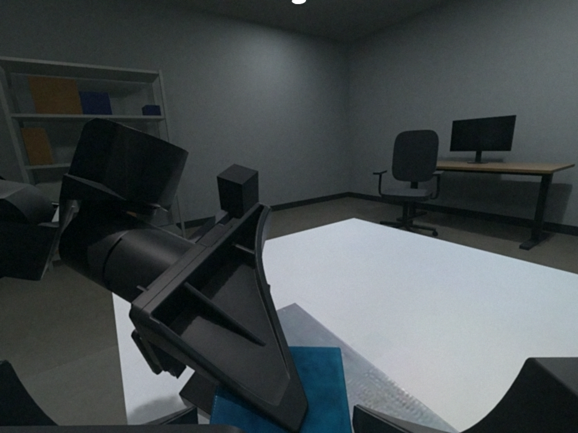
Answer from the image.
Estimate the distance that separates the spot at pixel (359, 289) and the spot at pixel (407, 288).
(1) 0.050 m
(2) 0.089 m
(2)
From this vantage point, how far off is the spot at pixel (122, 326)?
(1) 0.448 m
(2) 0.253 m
(1)
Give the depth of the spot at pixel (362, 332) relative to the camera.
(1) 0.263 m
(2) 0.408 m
(2)
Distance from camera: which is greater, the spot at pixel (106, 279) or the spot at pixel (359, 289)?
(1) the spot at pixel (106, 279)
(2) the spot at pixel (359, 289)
(2)
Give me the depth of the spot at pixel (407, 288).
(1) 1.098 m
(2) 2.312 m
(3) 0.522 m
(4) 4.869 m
(3)
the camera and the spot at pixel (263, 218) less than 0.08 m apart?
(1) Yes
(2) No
(2)
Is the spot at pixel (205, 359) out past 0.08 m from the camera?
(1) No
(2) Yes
(2)
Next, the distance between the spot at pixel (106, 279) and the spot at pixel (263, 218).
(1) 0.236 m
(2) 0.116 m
(2)
